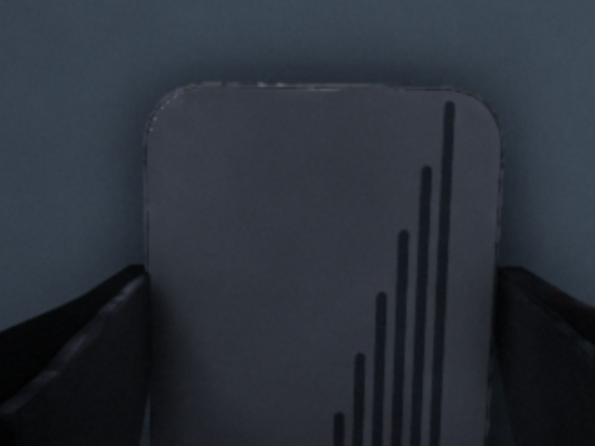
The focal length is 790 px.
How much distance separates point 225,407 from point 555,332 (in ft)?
0.226

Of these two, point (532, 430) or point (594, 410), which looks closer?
point (594, 410)

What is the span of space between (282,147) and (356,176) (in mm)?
16

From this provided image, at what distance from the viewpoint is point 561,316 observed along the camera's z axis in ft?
0.432

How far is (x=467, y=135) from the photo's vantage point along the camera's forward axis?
0.154m

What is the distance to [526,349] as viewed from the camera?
0.474 ft

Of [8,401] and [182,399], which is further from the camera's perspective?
[182,399]

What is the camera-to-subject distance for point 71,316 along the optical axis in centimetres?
12.9

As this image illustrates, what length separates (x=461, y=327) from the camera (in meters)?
0.162

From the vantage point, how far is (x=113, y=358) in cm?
13.3

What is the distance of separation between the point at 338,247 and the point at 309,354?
23 mm

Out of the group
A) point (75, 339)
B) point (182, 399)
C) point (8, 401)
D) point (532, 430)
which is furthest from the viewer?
point (182, 399)

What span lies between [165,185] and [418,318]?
57 mm

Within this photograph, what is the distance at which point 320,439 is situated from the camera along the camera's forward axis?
0.165 metres

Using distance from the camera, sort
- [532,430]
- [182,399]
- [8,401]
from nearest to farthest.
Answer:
1. [8,401]
2. [532,430]
3. [182,399]

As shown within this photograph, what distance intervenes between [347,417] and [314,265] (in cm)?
3.3

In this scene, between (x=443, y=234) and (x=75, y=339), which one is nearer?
(x=75, y=339)

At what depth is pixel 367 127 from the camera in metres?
0.154

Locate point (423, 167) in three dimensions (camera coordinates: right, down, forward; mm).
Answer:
(25, -11, 155)

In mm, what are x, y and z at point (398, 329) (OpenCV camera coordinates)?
(20, 21, 161)

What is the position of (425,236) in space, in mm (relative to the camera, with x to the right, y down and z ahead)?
(25, 3, 158)

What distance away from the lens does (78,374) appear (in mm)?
116

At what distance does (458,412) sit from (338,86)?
0.234 feet
